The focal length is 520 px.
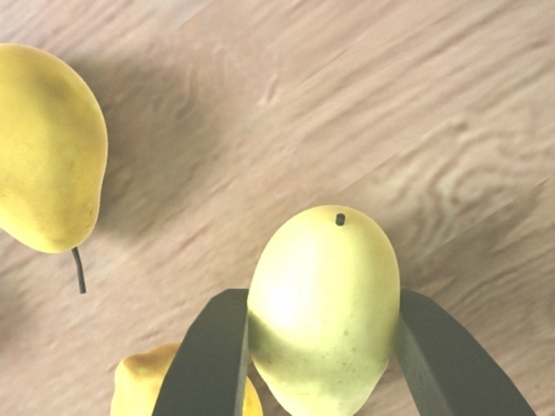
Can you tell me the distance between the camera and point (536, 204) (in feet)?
0.801

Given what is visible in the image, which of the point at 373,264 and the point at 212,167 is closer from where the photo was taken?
the point at 373,264

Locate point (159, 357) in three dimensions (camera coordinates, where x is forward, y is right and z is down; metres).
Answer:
(0.221, -0.050, 0.064)

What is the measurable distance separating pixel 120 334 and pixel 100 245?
48mm

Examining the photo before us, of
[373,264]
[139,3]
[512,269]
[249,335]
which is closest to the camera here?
[373,264]

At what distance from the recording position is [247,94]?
232mm

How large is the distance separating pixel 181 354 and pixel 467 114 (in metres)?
0.162

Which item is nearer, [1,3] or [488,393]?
[488,393]

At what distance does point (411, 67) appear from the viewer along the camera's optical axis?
0.750ft

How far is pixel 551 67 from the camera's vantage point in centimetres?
22.8

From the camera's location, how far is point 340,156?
23.9 cm

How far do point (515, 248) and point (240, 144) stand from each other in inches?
5.51

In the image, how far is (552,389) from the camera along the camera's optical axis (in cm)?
26.9

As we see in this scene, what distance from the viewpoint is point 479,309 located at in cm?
25.8

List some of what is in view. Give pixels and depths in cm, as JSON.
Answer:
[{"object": "yellow fruit", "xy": [293, 308], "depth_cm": 17.0}]

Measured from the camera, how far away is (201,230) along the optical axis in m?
0.249

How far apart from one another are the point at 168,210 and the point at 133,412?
0.294ft

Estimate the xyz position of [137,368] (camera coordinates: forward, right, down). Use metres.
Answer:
(0.214, -0.058, 0.066)
